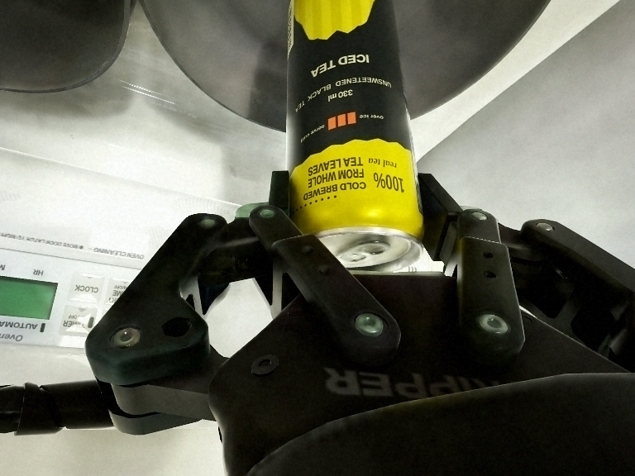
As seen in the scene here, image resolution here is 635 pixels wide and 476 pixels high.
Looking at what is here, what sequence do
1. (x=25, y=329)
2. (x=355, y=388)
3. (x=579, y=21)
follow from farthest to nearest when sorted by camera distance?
(x=579, y=21), (x=25, y=329), (x=355, y=388)

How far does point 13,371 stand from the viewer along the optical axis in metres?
0.191

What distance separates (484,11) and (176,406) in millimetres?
256

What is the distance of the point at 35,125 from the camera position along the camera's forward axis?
25.6 centimetres

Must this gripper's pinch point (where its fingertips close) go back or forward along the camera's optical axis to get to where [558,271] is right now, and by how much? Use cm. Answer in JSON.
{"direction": "back", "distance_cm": 4.8}

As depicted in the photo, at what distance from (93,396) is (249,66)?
0.227m

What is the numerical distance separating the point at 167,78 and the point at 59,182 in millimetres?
141

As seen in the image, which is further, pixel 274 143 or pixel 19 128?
pixel 274 143

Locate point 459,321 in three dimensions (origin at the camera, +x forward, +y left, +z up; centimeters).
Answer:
(8.1, -3.0, -1.8)

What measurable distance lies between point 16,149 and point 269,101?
0.186m

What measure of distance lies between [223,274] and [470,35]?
21.6cm

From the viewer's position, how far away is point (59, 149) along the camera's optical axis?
264 mm

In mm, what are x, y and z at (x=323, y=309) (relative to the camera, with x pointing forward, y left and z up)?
(80, -1, -15)

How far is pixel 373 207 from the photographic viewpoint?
130 millimetres

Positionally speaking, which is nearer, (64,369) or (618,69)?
(64,369)

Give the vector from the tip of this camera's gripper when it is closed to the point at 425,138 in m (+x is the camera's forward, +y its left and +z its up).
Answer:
(0.218, -0.096, 0.079)

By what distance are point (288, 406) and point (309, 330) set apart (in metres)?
0.020

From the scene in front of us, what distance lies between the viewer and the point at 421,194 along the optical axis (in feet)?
0.516

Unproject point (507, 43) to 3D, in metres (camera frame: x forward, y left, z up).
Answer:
(0.218, -0.105, 0.109)

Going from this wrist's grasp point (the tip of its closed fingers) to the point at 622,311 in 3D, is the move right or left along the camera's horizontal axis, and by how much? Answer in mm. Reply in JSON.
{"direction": "right", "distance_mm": 61}

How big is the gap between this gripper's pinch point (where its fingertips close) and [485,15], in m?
0.146

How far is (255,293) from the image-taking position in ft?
0.870

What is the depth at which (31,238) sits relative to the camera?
201 mm

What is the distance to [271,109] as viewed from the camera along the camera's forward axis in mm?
264

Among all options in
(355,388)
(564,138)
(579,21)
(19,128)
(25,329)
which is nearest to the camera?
(355,388)

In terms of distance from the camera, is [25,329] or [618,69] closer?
[25,329]

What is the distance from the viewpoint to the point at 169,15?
0.199m
